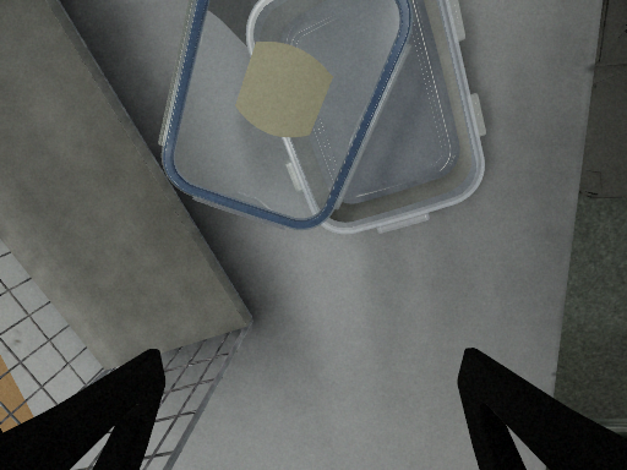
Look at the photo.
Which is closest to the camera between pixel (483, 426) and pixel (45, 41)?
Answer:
pixel (483, 426)
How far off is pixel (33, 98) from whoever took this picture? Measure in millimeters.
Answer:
235
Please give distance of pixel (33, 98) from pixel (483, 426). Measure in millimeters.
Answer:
294
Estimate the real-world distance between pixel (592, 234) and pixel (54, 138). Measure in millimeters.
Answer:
997
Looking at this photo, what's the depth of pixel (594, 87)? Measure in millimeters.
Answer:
513
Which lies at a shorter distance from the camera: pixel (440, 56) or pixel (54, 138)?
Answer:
pixel (440, 56)
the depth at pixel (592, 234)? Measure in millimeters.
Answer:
836
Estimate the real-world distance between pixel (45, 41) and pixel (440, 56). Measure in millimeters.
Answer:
226
